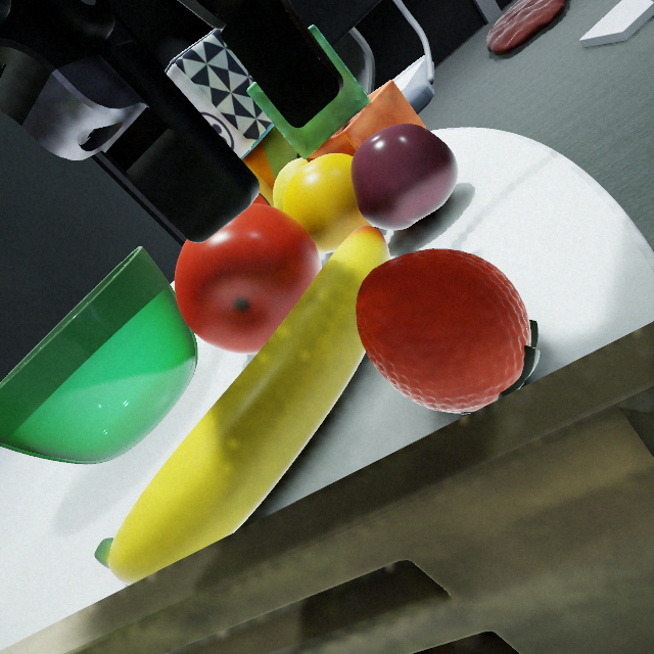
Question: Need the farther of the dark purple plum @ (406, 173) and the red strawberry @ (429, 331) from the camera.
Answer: dark purple plum

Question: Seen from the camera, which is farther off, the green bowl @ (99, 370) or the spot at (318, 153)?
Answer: spot at (318, 153)

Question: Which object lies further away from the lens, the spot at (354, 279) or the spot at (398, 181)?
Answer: spot at (398, 181)

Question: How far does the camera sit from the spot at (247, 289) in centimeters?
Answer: 23.6

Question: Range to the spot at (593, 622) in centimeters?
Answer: 6.7

